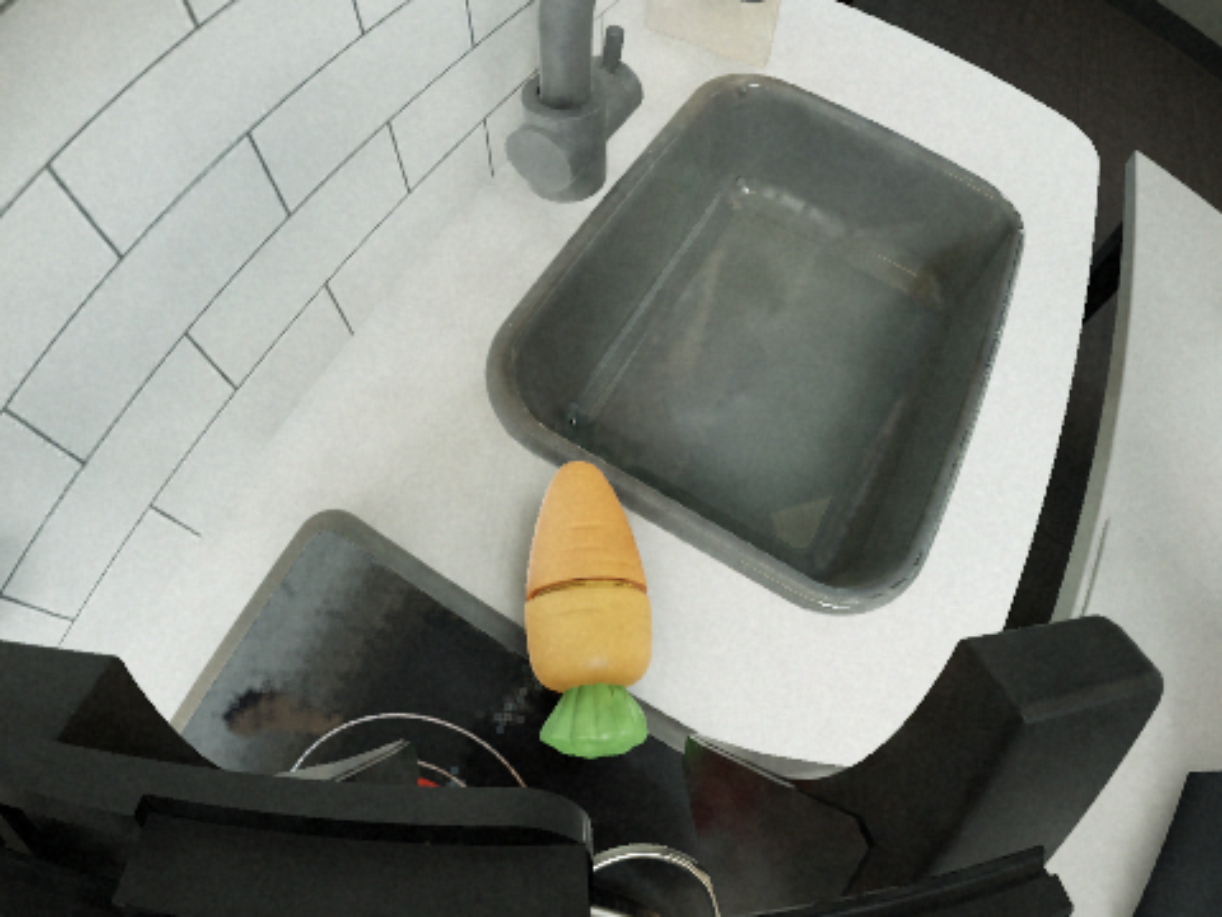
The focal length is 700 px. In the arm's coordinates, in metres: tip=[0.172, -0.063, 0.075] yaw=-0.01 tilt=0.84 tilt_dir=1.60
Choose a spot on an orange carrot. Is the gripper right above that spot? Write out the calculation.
Orange carrot: pixel (584, 500)
Spot straight below the gripper: (557, 749)
Gap right in the picture ≈ 0.010 m
Gap up in the picture ≈ 0.073 m
Picture right, in the arm's axes = (cos(yaw), sin(yaw)) = (cos(-0.01), sin(-0.01)) = (1.000, -0.010)
Picture up, in the arm's axes = (-sin(yaw), cos(yaw)) = (0.010, 1.000)
Move = gap right × picture right + gap up × picture up = 0.010 × (1.000, -0.010) + 0.073 × (0.010, 1.000) = (0.011, 0.073) m
Target = tip + move = (0.172, -0.063) + (0.011, 0.073) = (0.183, 0.010) m
Length of the move = √(0.011² + 0.073²) = 0.074 m
Lined up (within 0.02 m)? 0.074 ≥ 0.02, so no
